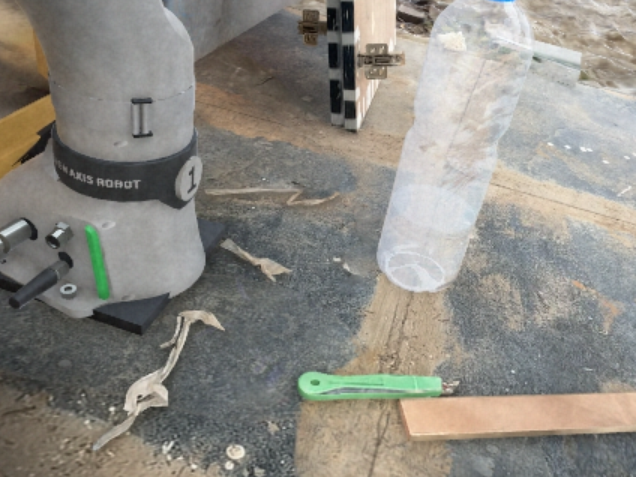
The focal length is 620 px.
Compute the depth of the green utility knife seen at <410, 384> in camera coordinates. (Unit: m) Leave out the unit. 0.535
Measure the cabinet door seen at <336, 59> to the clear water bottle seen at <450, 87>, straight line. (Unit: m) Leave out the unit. 0.406
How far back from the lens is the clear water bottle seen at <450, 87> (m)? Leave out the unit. 0.521
